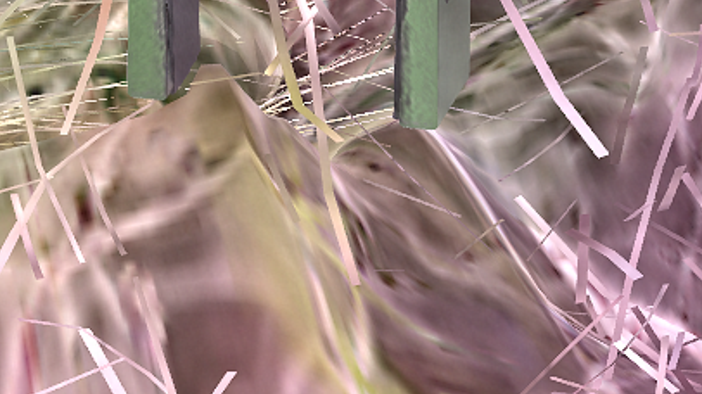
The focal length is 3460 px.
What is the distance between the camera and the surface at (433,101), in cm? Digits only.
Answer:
62.5
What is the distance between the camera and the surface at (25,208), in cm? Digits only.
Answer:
81.1
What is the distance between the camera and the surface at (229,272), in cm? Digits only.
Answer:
83.0
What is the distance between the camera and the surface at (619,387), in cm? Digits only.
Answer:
86.3
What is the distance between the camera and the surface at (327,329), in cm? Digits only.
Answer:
83.6
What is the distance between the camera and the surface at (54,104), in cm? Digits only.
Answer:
87.1
